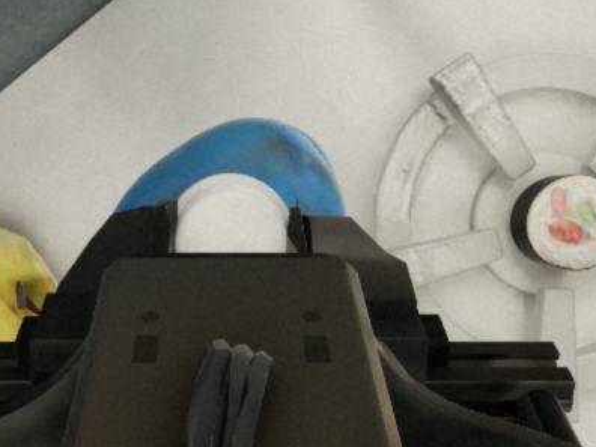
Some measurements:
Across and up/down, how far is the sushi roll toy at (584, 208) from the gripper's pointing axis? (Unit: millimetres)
Move 123mm to the right and 53mm down.
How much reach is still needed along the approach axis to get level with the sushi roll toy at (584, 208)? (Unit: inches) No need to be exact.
That'd be 5in.
